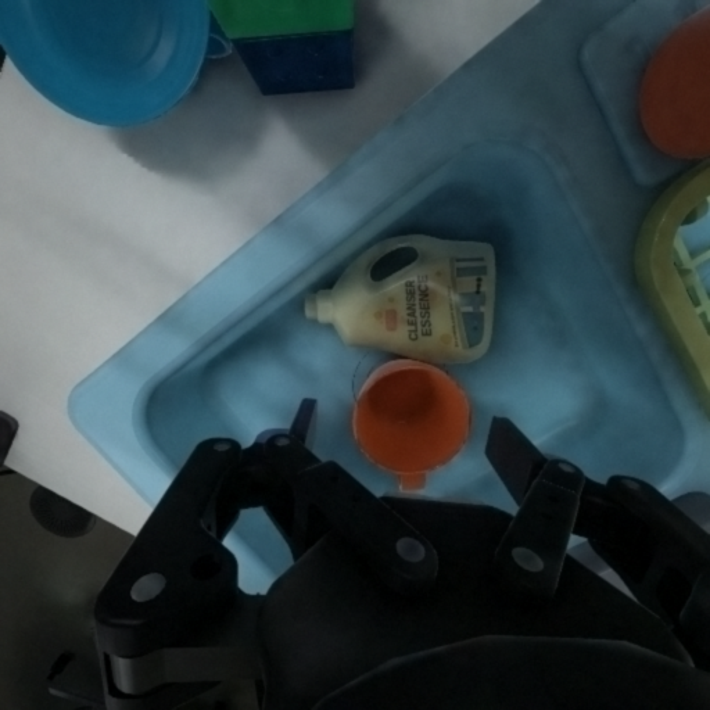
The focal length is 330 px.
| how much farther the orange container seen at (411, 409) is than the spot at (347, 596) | 13.7 centimetres |
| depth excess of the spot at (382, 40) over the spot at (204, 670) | 12.5 centimetres |
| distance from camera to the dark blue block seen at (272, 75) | 17.8 centimetres |
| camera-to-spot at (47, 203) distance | 21.5 centimetres |
